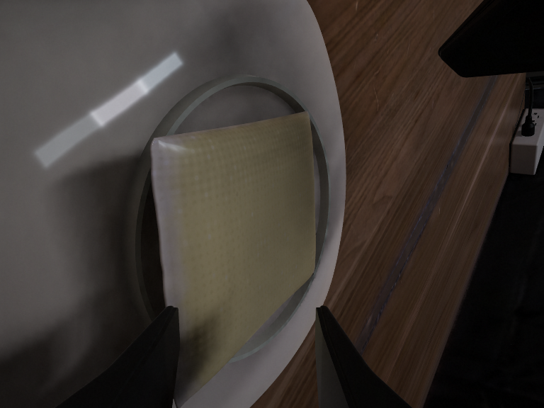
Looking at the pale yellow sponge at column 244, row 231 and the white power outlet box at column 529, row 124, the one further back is the white power outlet box.
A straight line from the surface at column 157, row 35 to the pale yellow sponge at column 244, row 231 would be 7 cm long.
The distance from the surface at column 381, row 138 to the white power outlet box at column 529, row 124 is 62 cm.
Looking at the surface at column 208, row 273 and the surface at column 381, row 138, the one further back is the surface at column 381, row 138.
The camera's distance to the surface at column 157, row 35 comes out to 13 cm.
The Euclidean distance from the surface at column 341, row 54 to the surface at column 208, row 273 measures 20 cm.
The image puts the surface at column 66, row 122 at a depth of 12 cm.
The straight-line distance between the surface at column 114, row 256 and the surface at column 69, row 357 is 3 cm.
